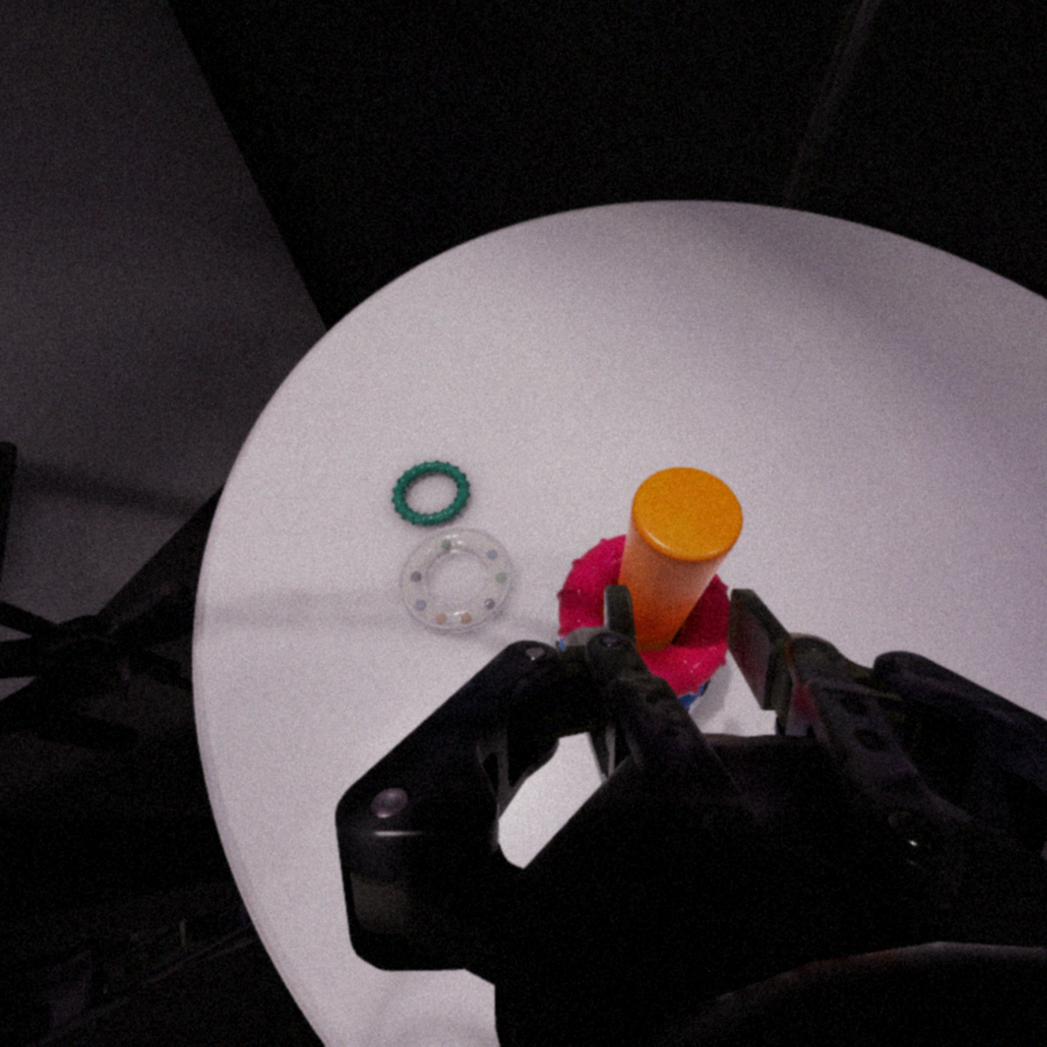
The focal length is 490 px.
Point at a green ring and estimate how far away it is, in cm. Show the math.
Position in the image: (442, 468)
Edge pixels: (394, 494), (470, 494)
Span in pixels = 470 - 394 = 76 px
Physical span ≈ 6.1 cm
Depth = focal length * physical span / span in pixels = 490 * 6.1 / 76 = 39.3 cm
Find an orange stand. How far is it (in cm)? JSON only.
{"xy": [697, 505], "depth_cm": 17.7}
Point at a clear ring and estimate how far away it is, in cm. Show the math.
Position in the image: (415, 592)
Edge pixels: (398, 578), (513, 578)
Span in pixels = 513 - 398 = 115 px
Physical span ≈ 8.2 cm
Depth = focal length * physical span / span in pixels = 490 * 8.2 / 115 = 34.9 cm
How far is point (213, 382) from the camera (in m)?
1.56
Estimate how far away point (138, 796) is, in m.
1.22
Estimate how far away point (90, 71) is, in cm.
106.4
